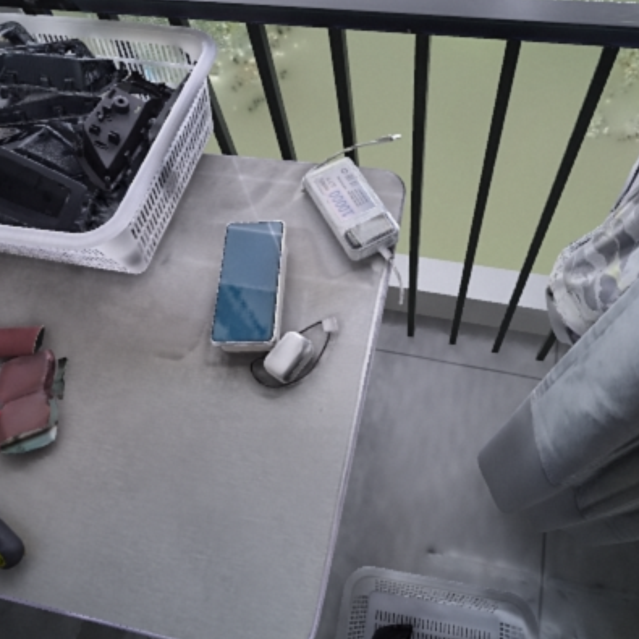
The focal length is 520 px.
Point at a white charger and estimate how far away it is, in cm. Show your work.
Location: (355, 196)
Opposite edges: (342, 245), (390, 215)
Span in the image = sqrt((390 - 342)**2 + (245 - 215)**2) = 57 px
True span ~ 7.4 cm
Distance from the camera = focal length * true span / span in the image = 520 * 7.4 / 57 = 67.5 cm
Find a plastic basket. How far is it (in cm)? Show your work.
Location: (361, 578)
Opposite edges: (340, 614), (535, 614)
Span in the image = 535 - 340 = 195 px
True span ~ 36.3 cm
Distance from the camera = focal length * true span / span in the image = 520 * 36.3 / 195 = 96.8 cm
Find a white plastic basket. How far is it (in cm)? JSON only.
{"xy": [46, 241], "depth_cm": 55.5}
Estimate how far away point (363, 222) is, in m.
0.668
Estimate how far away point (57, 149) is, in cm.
68.9
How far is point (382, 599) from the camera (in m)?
1.123
